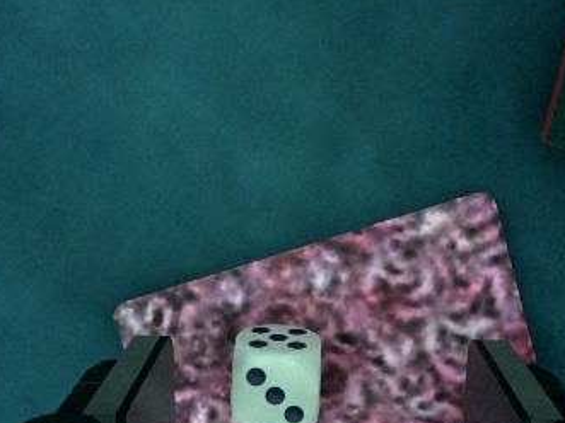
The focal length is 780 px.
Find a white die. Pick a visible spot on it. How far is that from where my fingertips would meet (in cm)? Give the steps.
Where the fingertips would meet: at (319, 388), depth ≈ 15.1 cm
White die: at (277, 362), depth ≈ 15.2 cm
Forward = object depth − fingertip depth = 15.2 − 15.1 = 0.1 cm
Right of the fingertips ≈ -0.8 cm
Down from the fingertips ≈ -0.5 cm
Straight-line distance = √(forward² + right² + down²) = √(0.1² + (-0.8)² + (-0.5)²) = 0.9 cm
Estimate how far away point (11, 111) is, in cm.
16.1
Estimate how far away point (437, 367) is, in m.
0.17
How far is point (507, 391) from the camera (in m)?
0.12
